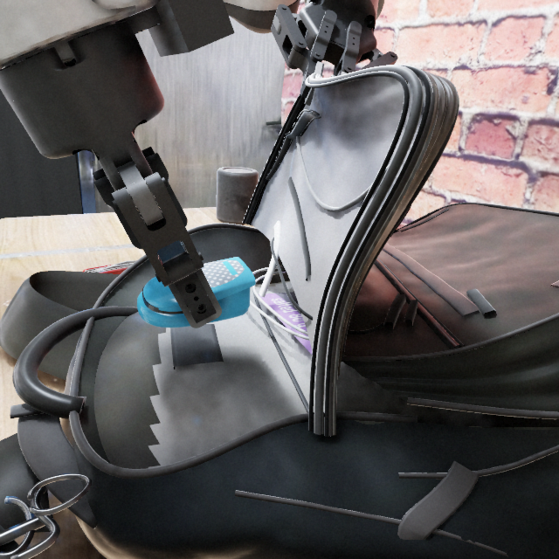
depth reading for the spot at x=485, y=341: 11 in
farther one between the spot at x=401, y=502 and the spot at x=61, y=199: the spot at x=61, y=199
the spot at x=16, y=204 depth: 75 in
estimated depth of the spot at x=476, y=301: 12 in
